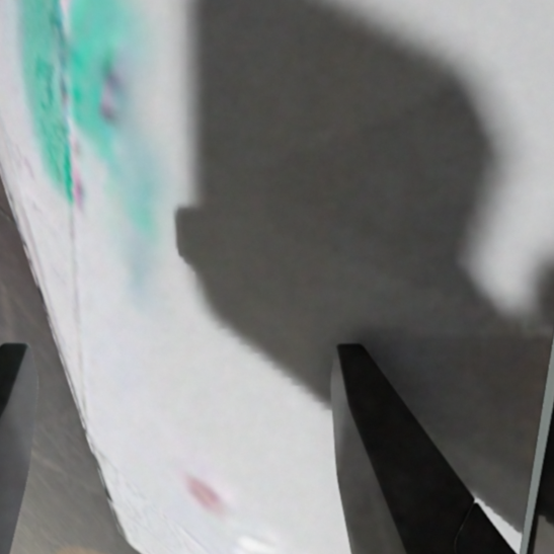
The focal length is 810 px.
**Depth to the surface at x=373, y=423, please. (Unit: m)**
about 0.109 metres

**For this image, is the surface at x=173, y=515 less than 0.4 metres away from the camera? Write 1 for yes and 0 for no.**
1

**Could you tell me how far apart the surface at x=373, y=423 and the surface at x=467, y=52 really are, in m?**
about 0.049 metres

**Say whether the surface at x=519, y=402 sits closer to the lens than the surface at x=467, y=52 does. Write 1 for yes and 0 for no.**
0

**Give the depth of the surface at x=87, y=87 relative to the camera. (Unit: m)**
about 0.137 metres

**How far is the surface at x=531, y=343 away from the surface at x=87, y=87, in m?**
about 0.083 metres

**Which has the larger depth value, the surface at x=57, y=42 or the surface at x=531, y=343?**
the surface at x=57, y=42

